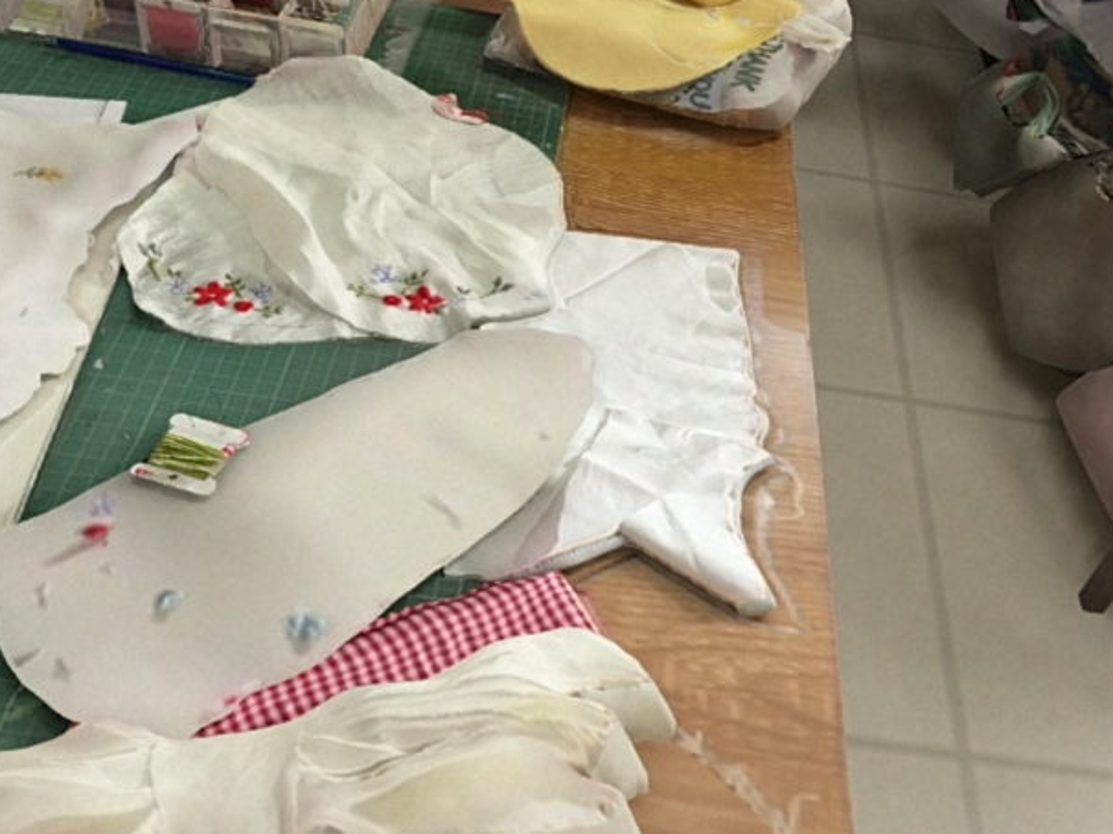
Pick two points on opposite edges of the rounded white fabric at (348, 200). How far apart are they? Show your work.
Real size: about 22.8 cm
Edge pixels: (145, 202), (562, 198)
Apparent size = sqrt((562 - 145)^2 + (202 - 198)^2) = 417 px
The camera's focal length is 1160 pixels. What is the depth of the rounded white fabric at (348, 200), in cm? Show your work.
Distance = focal length * real size / apparent size = 1160 * 22.8 / 417 = 63.4 cm
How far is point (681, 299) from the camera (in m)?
0.641
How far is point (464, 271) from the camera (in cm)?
62.3
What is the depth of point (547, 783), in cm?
37.1
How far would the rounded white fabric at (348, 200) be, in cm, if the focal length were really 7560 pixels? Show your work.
Distance = focal length * real size / apparent size = 7560 * 22.8 / 417 = 413.4 cm
